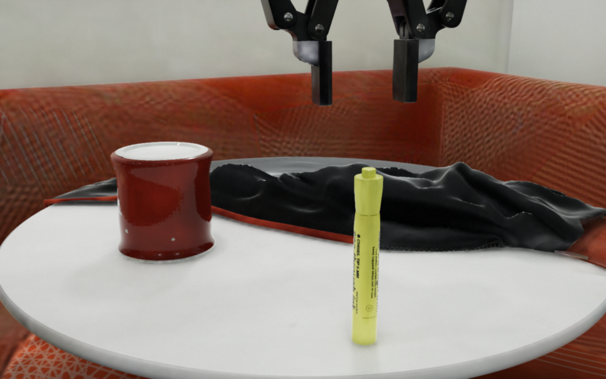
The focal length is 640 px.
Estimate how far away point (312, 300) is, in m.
0.500
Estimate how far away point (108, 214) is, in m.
0.711
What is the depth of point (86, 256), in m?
0.589
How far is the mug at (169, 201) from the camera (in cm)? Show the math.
Actual span: about 8.3 cm
Edges: (117, 204), (211, 199)
Span in pixels = sqrt((211 - 117)^2 + (204 - 199)^2) = 94 px
Distance from the camera = focal length * actual span / span in pixels = 640 * 8.3 / 94 = 56.5 cm
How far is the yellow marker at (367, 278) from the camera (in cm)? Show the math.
Actual span: about 1.7 cm
Edges: (352, 278), (378, 278)
Span in pixels = 378 - 352 = 26 px
Distance from the camera = focal length * actual span / span in pixels = 640 * 1.7 / 26 = 41.8 cm
